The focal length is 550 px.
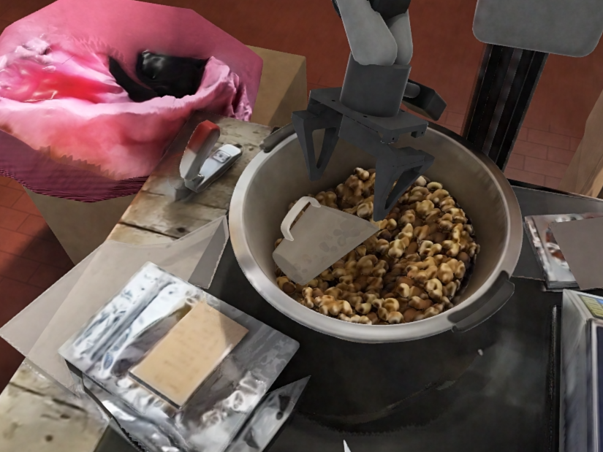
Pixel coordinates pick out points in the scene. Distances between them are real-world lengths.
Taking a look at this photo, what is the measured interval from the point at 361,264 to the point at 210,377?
204 millimetres

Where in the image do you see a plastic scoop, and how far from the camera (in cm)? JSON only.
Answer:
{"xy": [327, 226], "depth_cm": 58.1}

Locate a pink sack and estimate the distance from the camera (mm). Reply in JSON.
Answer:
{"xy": [82, 55], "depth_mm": 834}

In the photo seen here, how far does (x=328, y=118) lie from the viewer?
1.829ft

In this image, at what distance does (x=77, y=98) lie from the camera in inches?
30.55

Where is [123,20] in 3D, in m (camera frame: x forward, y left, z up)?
(0.901, 0.289, 0.336)

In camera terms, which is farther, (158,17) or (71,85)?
(158,17)

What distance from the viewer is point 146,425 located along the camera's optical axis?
567mm

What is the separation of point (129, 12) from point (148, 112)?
8.70 inches

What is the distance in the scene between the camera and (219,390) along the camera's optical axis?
0.588 m

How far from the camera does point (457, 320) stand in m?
0.487

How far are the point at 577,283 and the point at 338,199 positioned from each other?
0.309 metres

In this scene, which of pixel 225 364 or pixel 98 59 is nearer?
pixel 225 364

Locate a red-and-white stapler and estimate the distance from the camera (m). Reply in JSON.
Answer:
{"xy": [204, 173], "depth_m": 0.792}

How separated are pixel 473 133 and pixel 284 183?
0.526 meters

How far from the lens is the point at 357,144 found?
19.34 inches

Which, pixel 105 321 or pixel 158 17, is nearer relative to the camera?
pixel 105 321

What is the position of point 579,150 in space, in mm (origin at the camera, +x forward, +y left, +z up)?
(1487, -777, 210)

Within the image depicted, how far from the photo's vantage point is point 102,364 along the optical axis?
2.018ft

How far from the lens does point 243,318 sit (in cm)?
63.9
